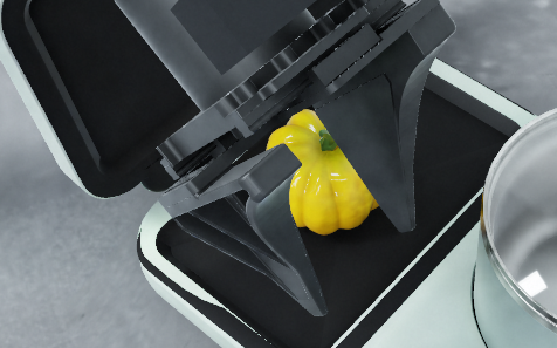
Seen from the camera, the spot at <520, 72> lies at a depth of 76.6 cm.
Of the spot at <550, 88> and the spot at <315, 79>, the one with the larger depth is the spot at <550, 88>.
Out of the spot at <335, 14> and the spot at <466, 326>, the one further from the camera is the spot at <466, 326>.
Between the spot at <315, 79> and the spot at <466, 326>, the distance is 28.4 cm.
